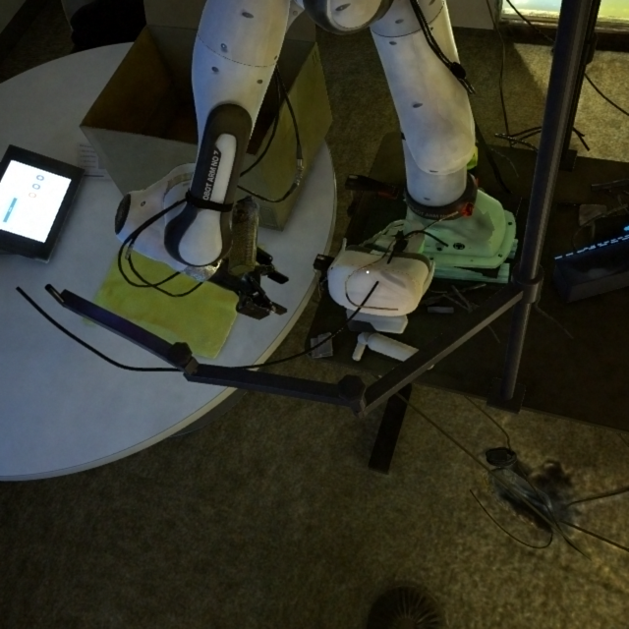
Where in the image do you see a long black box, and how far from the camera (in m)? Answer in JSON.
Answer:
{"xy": [613, 271], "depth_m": 1.243}

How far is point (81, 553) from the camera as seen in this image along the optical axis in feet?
6.688

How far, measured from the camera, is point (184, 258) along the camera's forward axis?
0.981 metres

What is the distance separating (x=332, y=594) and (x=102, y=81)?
64.51 inches

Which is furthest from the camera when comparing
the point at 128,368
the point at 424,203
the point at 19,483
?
the point at 19,483

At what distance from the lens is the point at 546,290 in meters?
1.318

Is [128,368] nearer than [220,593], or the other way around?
[128,368]

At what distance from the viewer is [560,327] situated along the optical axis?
4.114ft

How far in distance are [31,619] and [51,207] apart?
120.2cm

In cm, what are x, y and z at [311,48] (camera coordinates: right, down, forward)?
(-0.8, -61.9, 156.1)

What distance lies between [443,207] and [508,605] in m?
1.134

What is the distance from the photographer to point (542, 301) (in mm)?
1308

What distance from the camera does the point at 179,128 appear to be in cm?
184.3

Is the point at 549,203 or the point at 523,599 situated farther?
the point at 523,599

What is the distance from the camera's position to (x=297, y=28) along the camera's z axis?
1.539 metres

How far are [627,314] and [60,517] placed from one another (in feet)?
5.736

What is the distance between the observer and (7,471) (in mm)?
1420

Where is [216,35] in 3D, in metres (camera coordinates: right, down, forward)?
(-0.122, -0.348, 0.836)
